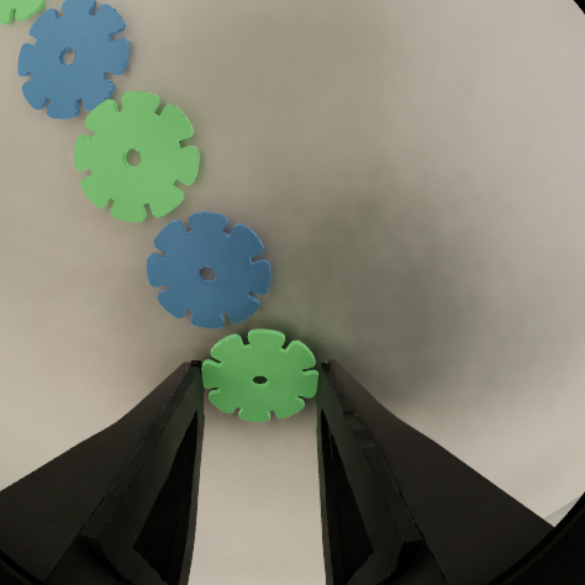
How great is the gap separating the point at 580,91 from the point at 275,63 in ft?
0.300

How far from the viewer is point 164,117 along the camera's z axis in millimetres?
74

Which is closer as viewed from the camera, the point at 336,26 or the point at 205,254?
the point at 336,26

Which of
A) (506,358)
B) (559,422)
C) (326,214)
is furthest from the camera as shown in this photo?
(559,422)

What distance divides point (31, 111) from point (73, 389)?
96mm

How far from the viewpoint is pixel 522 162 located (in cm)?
8.4

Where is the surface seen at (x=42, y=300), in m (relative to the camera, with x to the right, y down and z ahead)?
(-0.079, 0.002, 0.096)

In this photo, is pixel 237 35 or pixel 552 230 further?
pixel 552 230

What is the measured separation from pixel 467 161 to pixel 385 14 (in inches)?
1.66

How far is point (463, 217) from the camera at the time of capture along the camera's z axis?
9.1cm

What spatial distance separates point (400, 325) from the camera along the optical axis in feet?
0.345

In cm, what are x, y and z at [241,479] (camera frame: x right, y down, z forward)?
(-2.0, 7.8, 13.7)

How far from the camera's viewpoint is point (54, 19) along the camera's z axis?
5.8 centimetres

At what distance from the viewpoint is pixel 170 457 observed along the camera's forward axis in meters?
0.061

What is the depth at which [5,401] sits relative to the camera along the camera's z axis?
0.381 ft

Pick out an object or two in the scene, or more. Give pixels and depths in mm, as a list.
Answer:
- green snowflake block (231, 396): 101 mm
- blue snowflake block (49, 25): 59 mm

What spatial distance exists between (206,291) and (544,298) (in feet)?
0.361

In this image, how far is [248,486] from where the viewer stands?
14.0 cm
